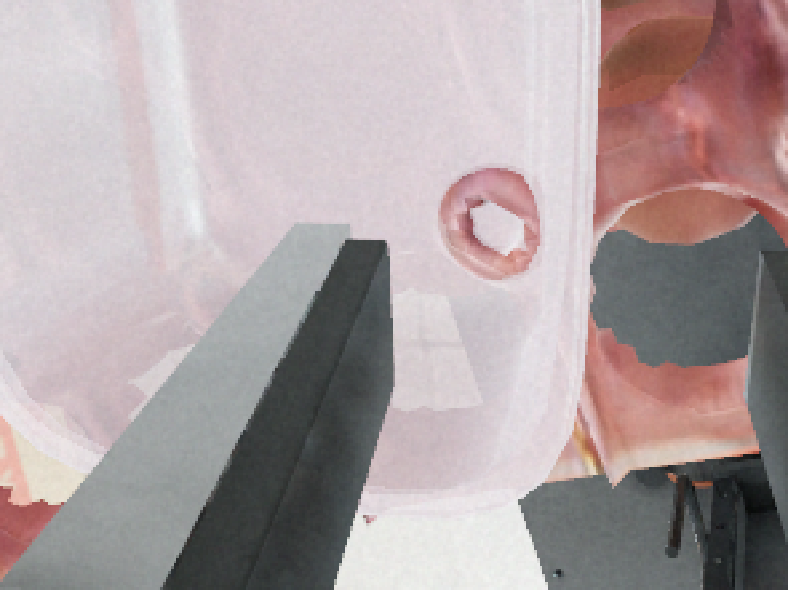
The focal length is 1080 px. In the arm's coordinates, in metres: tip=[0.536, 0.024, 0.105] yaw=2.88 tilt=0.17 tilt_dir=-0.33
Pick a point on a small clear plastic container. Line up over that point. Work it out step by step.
Small clear plastic container: pixel (137, 188)
Where the gripper would land: (688, 29)
Gap right in the image ≈ -0.072 m
Gap up in the image ≈ -0.014 m
Image right, in the arm's axes = (cos(yaw), sin(yaw)) = (cos(2.88), sin(2.88)) = (-0.966, 0.259)
Image up, in the arm's axes = (-sin(yaw), cos(yaw)) = (-0.259, -0.966)
Move = gap right · image right + gap up · image up = -0.072 · (-0.966, 0.259) + (-0.014) · (-0.259, -0.966) = (0.073, -0.005) m
Goal = tip + move = (0.536, 0.024) + (0.073, -0.005) = (0.609, 0.019) m
Distance to move = √(0.073² + (-0.005)²) = 0.073 m
Already lined up (within 0.02 m)? 0.073 ≥ 0.02, so no
